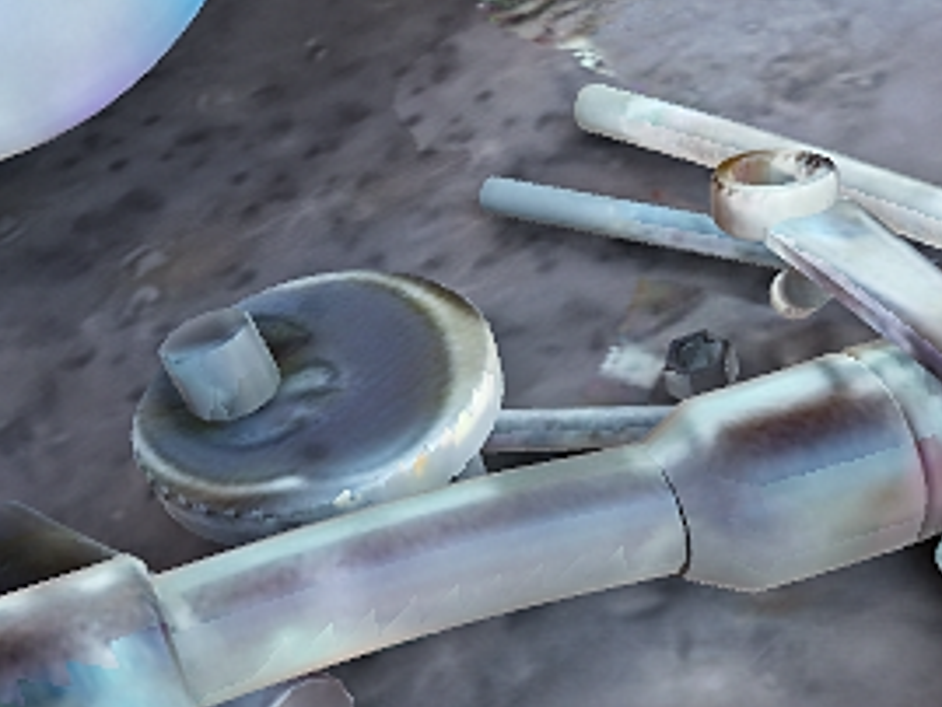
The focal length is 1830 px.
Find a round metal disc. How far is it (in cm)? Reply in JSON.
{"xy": [376, 355], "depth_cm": 26.7}
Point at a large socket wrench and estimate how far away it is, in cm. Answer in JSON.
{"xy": [19, 698], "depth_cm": 22.3}
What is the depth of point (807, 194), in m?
0.27
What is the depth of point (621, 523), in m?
0.25
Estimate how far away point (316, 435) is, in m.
0.26
